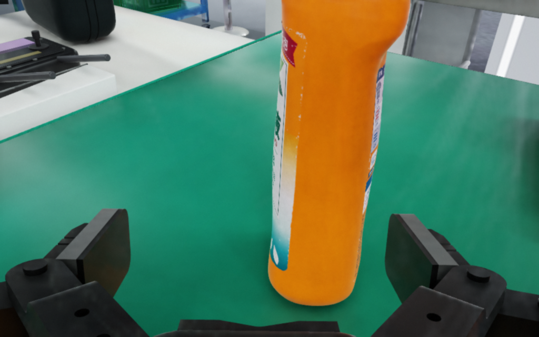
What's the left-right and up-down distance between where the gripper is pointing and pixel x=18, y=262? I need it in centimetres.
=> left 20.3cm and down 11.7cm
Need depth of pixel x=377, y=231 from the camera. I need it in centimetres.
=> about 42.1cm
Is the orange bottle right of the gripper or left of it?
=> right
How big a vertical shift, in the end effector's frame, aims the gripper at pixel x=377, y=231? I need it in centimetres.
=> down 11.2cm
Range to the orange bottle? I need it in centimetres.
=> about 26.7cm
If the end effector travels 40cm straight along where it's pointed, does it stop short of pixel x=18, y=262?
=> no
